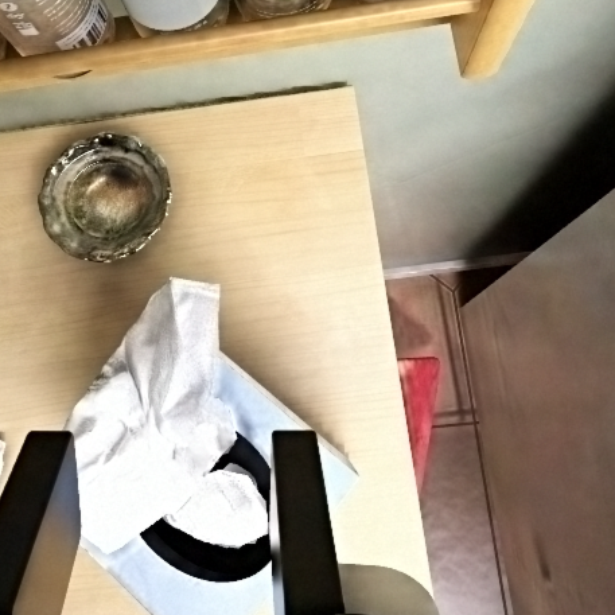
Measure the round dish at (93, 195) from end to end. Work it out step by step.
True span ≈ 9.2 cm
Endpoints: (58, 244), (153, 149)
Span in the image = √((153 - 58)² + (244 - 149)²) = 134 px
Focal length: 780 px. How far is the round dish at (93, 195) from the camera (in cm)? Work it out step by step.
Depth = focal length · true span / span in the image = 780 · 9.2 / 134 = 53.6 cm
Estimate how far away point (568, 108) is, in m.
0.691
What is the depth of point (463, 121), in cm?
69.5
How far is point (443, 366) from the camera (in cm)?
139.8
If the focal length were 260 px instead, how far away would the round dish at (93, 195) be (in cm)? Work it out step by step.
Depth = focal length · true span / span in the image = 260 · 9.2 / 134 = 17.9 cm
